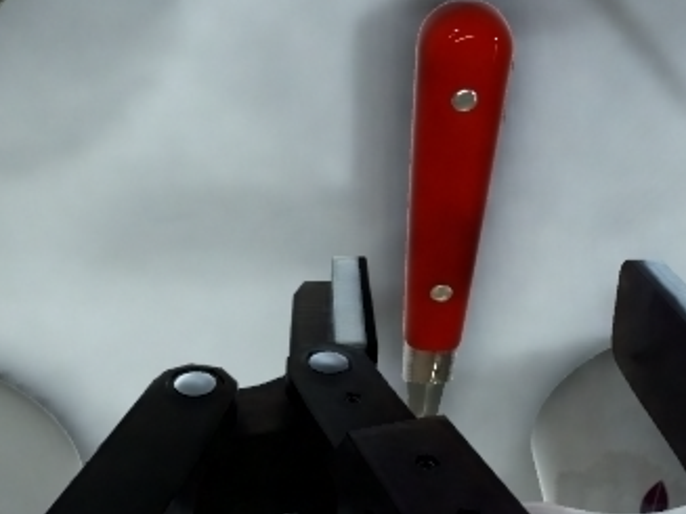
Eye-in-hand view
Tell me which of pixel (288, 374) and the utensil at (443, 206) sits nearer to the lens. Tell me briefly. The nearer to the camera, of pixel (288, 374) and the utensil at (443, 206), is pixel (288, 374).
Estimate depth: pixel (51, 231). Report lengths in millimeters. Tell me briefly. Relative to the camera, pixel (51, 231) sits at a depth of 196 mm.
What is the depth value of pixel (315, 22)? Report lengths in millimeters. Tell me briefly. Relative to the camera, pixel (315, 22) sits at a depth of 163 mm.
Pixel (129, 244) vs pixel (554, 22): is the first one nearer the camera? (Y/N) N.
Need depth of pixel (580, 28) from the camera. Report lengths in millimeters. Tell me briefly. Measured from the camera, pixel (580, 28) is 166 mm away.
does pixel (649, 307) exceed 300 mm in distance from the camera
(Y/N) N.
